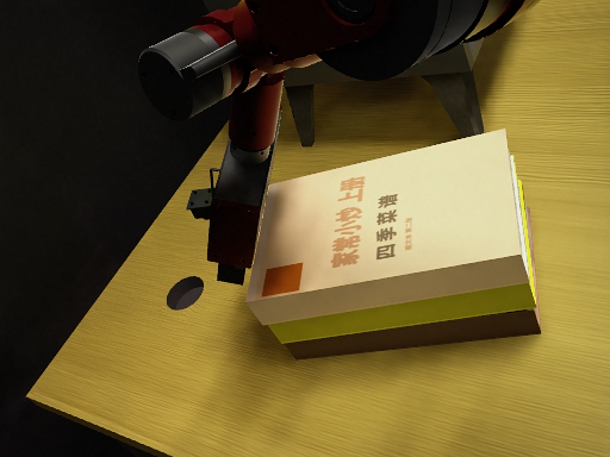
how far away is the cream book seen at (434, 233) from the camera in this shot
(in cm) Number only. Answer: 66.4
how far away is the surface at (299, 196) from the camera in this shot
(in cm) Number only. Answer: 77.9
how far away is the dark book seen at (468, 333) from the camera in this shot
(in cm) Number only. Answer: 70.4
